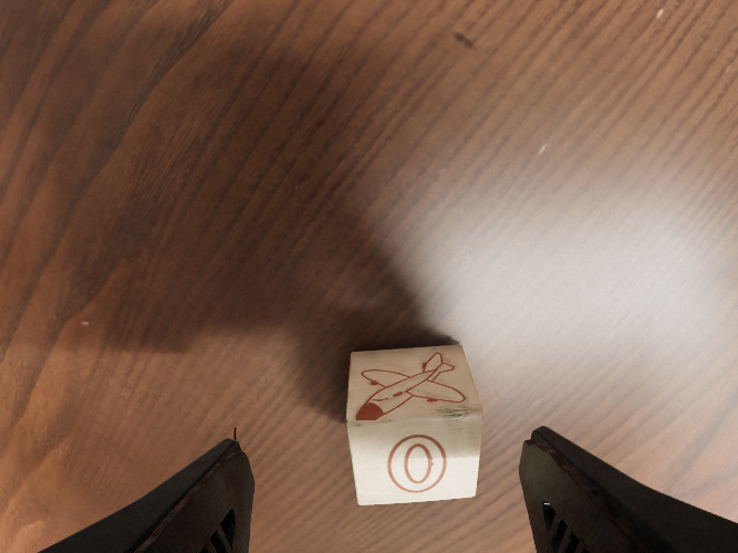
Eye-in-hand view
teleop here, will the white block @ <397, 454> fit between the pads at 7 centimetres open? Yep
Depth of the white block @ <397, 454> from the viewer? 10.1 centimetres
